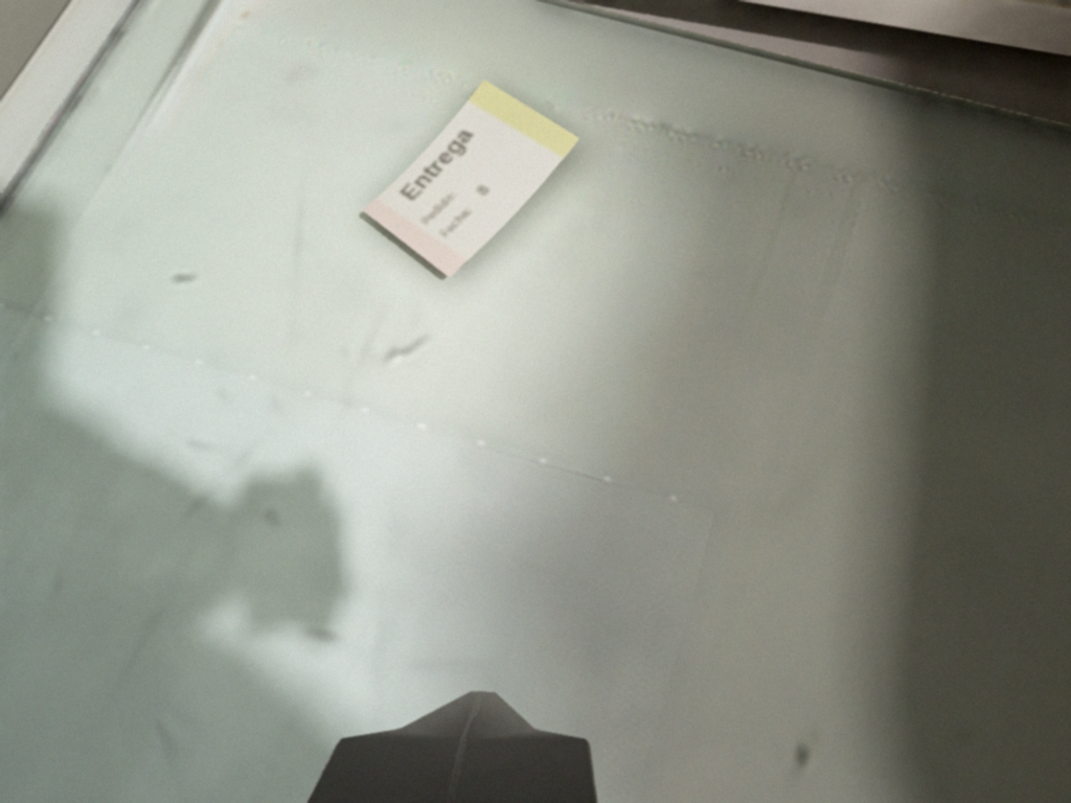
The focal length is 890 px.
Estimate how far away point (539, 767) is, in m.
0.081
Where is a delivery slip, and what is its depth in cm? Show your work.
Location: (451, 207)
Endpoints: (408, 245), (533, 109)
Size in pixels = sqrt((533 - 408)^2 + (245 - 109)^2) = 185 px
Physical size ≈ 5.8 cm
Depth = focal length * physical size / size in pixels = 890 * 5.8 / 185 = 27.9 cm
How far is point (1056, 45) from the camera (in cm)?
24.6
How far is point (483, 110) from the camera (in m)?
0.277
